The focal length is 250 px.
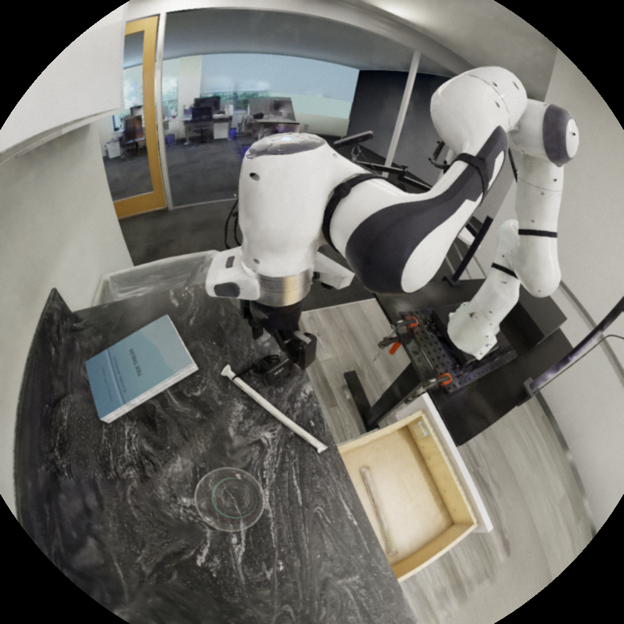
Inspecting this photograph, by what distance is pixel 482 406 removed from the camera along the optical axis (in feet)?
1.945

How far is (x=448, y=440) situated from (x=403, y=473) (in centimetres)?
13.9

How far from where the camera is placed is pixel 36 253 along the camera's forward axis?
0.319 metres

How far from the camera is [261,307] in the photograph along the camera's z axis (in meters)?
0.302

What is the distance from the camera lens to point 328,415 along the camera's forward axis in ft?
4.175

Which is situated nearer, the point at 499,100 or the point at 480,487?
the point at 499,100

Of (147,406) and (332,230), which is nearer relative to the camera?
(332,230)

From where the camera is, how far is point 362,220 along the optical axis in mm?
202

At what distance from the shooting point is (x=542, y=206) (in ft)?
1.033

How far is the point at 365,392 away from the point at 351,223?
52.55 inches

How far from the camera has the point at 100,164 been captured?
0.620 metres

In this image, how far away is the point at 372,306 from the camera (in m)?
1.866

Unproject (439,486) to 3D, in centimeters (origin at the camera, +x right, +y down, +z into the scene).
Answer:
(32.0, 44.0, 46.1)

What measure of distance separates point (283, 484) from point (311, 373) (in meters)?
1.098

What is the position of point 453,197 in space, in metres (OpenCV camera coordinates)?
(0.123, -0.100, 0.177)

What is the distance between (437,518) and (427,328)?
0.574 meters

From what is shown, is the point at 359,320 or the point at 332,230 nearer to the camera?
the point at 332,230
